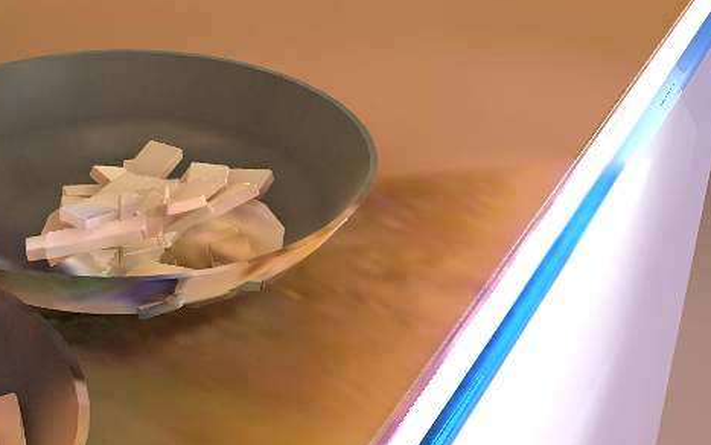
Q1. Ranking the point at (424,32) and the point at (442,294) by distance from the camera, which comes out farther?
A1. The point at (424,32).

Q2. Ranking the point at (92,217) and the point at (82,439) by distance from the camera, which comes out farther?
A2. The point at (92,217).

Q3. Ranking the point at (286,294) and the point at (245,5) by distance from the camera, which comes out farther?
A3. The point at (245,5).

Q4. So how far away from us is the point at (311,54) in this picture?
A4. Approx. 97.5 centimetres.

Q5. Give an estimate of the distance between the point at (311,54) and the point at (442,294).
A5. Approx. 30.0 centimetres.

